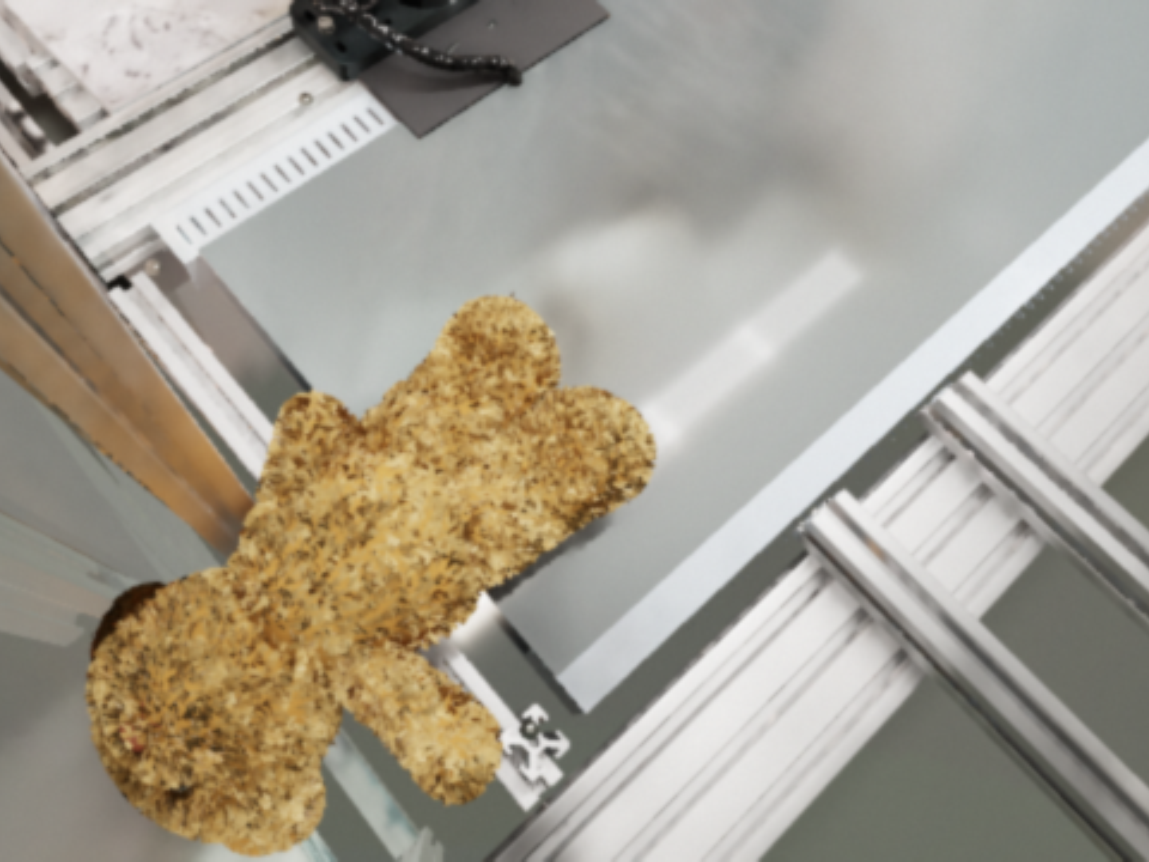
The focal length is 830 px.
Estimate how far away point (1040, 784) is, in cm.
43.6
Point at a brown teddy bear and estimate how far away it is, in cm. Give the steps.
Location: (535, 458)
Edges: (178, 835), (566, 385)
Apparent size = sqrt((566 - 178)^2 + (835 - 385)^2) = 594 px
Real size ≈ 28.9 cm
Depth = focal length * real size / apparent size = 830 * 28.9 / 594 = 40.4 cm
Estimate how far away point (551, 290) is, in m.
0.529
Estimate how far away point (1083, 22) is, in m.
0.634
